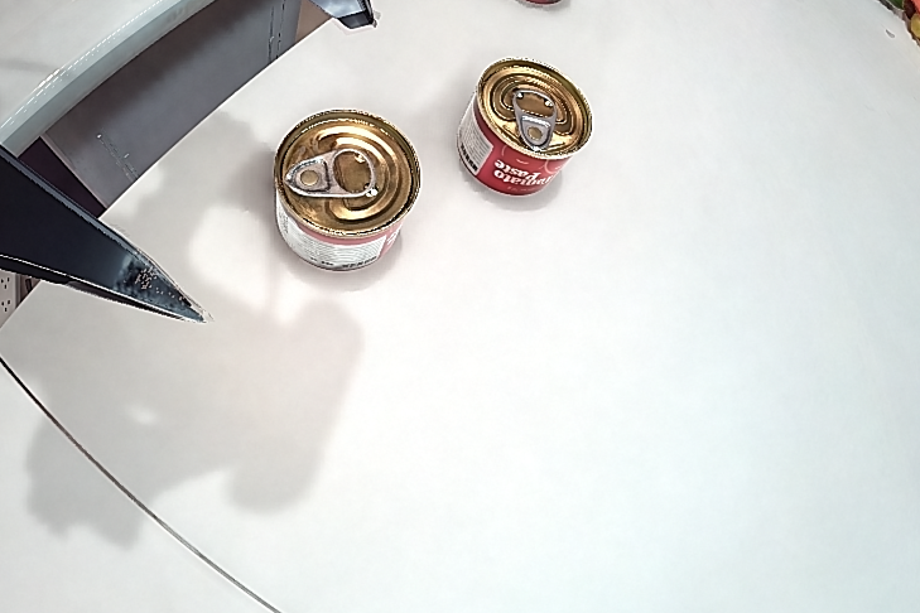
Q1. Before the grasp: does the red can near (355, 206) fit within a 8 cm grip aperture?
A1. Yes

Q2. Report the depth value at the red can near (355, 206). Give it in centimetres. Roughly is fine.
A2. 20 cm

